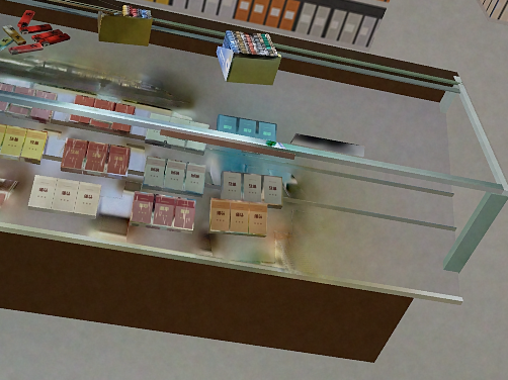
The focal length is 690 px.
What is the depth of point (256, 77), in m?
1.792
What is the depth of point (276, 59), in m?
1.767
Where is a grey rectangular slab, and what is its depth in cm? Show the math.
Location: (343, 148)
Opposite edges: (293, 138), (364, 151)
Size in pixels = sqrt((364 - 293)^2 + (151 - 138)^2) = 72 px
True size: about 17.5 cm
Distance from the camera = focal length * true size / size in pixels = 690 * 17.5 / 72 = 167.7 cm
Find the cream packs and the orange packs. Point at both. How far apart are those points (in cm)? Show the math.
Cream packs: at (44, 186), depth: about 174.4 cm
Orange packs: at (232, 214), depth: about 180.8 cm
Offset in the image plane: about 48.0 cm
Depth offset = 180.8 - 174.4 = 6.4 cm
Straight-line distance = sqrt(offset in the image plane^2 + depth offset^2) = sqrt(48.0^2 + 6.4^2) = 48.4 cm
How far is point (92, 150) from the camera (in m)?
1.821
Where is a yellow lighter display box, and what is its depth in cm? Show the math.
Location: (118, 28)
Opposite edges: (98, 26), (150, 32)
Size in pixels = sqrt((150 - 98)^2 + (32 - 26)^2) = 52 px
True size: about 13.6 cm
Distance from the camera = focal length * true size / size in pixels = 690 * 13.6 / 52 = 180.5 cm
